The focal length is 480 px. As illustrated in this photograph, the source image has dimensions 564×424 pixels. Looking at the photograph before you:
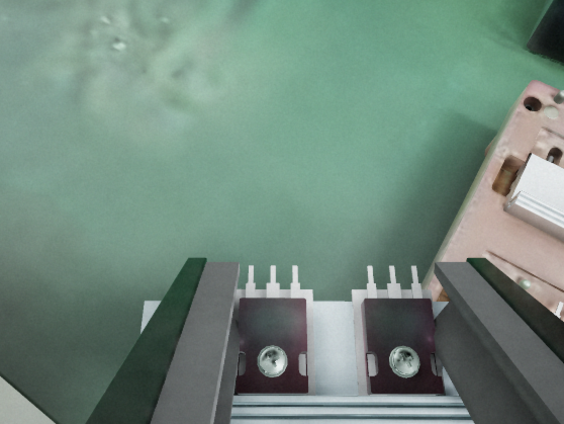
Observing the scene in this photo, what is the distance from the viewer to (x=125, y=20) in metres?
0.26

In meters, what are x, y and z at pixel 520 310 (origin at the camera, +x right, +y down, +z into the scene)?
(0.043, 0.018, 0.086)

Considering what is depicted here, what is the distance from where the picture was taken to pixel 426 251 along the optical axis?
207 mm

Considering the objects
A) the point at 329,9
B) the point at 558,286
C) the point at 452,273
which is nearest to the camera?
the point at 452,273

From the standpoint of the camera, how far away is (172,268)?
0.20m

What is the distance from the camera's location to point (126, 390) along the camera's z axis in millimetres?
65

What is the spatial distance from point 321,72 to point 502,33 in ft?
0.33

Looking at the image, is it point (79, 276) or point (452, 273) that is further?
point (79, 276)

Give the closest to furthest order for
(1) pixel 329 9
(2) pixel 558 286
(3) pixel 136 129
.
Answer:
(2) pixel 558 286 → (3) pixel 136 129 → (1) pixel 329 9

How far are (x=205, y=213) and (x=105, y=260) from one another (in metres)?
0.05

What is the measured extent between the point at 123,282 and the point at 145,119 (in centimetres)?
8.1

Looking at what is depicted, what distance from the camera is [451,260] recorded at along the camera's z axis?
0.16m

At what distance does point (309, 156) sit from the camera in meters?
0.22

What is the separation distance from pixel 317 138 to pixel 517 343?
0.16 meters

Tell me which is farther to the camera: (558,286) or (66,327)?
(66,327)

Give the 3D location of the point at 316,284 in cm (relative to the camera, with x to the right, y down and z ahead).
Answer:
(1.5, 3.0, 20.1)

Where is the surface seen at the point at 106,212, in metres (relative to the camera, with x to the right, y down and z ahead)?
(-0.079, 0.000, 0.213)

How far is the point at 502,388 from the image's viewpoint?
8.4cm

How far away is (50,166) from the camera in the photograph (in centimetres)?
22.2

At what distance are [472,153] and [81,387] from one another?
197mm

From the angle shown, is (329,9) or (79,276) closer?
(79,276)

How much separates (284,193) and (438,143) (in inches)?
3.06

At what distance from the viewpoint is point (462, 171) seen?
0.22m
